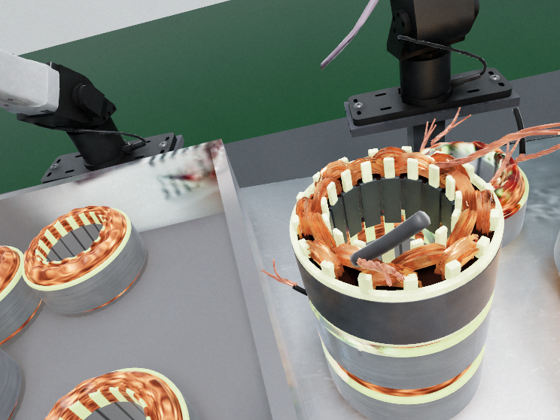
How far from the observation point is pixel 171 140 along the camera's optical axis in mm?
623

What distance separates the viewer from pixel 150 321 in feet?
1.31

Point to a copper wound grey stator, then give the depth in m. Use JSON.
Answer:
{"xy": [390, 305], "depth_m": 0.197}

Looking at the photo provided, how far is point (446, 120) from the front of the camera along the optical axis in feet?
5.84

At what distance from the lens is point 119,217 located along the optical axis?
43.8cm

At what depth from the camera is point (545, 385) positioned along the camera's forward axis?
0.29 meters

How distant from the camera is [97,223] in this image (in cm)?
45.8

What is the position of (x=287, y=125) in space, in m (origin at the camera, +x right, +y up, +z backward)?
(0.038, 0.411, -2.052)

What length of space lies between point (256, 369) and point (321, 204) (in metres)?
0.17

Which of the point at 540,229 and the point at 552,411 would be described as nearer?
the point at 552,411

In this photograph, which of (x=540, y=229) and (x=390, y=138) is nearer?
(x=540, y=229)

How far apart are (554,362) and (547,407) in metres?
0.04

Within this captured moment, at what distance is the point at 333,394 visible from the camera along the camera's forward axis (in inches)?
12.66

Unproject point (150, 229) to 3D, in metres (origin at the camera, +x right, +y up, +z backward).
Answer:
(-0.154, -0.023, -0.503)

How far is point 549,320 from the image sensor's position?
326mm

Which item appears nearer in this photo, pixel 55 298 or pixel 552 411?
pixel 552 411

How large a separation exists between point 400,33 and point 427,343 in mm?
382

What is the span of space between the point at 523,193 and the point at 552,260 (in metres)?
0.06
